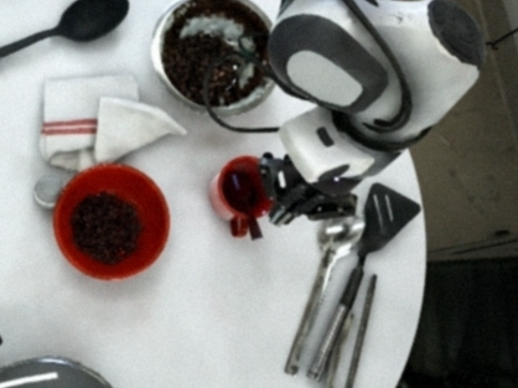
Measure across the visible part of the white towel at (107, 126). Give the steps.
Physical size ~ 12.7 cm
Edge pixels: (92, 78), (118, 157)
Size in the image = sqrt((118 - 92)**2 + (157 - 78)**2) = 83 px
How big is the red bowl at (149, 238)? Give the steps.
Physical size ~ 16.2 cm
Edge pixels: (111, 163), (111, 280)
Size in the image = 280 - 163 = 117 px
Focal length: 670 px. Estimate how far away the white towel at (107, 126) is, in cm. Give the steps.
Depth = focal length * physical size / size in the image = 670 * 12.7 / 83 = 102.5 cm
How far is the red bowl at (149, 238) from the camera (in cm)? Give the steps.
Depth = focal length * physical size / size in the image = 670 * 16.2 / 117 = 92.8 cm
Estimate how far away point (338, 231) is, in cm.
105.2
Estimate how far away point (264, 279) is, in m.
1.018
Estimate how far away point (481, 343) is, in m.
1.291
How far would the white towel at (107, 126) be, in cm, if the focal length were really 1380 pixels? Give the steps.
Depth = focal length * physical size / size in the image = 1380 * 12.7 / 83 = 211.2 cm
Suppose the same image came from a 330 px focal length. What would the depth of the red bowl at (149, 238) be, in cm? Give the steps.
Depth = focal length * physical size / size in the image = 330 * 16.2 / 117 = 45.7 cm
